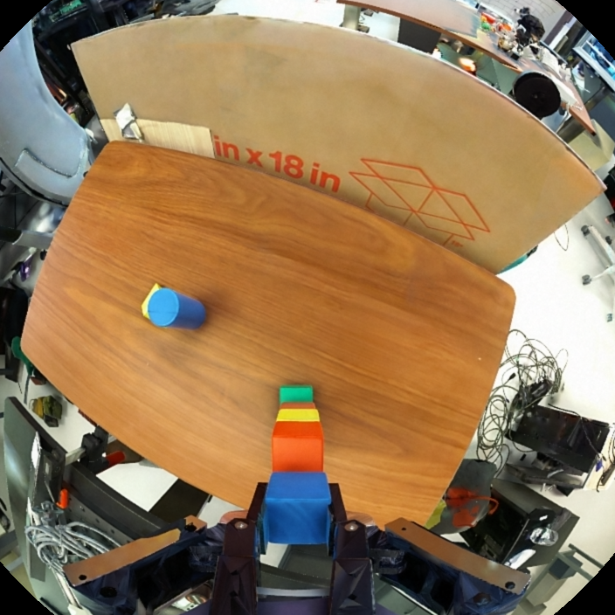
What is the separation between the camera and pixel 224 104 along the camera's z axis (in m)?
0.214

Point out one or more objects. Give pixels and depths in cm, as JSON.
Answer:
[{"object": "blue cylinder block", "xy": [168, 309], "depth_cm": 18.9}, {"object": "crumpled wad", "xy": [123, 114], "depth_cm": 24.1}, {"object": "white chair", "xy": [586, 278], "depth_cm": 101.5}]

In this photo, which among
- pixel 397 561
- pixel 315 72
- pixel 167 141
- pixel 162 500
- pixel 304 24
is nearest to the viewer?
pixel 397 561

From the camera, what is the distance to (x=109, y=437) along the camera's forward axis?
0.308 m

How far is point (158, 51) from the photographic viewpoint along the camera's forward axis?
15.7cm

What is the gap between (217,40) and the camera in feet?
0.476

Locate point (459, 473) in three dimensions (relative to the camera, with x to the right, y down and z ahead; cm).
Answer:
(56.1, 61.0, 77.2)

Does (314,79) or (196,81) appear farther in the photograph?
(196,81)

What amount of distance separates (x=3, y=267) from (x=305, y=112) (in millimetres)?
983

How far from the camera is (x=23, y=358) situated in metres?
0.876

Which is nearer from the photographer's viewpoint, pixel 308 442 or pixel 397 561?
pixel 397 561

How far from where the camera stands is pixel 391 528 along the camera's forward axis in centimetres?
7.3

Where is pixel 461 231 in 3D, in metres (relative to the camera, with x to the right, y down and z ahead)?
(0.167, -0.081, 0.255)

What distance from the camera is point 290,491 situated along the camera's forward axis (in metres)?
0.107

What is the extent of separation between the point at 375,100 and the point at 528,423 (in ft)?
4.381

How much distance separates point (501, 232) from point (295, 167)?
0.758ft

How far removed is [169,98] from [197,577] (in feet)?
1.282

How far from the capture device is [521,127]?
0.128 meters
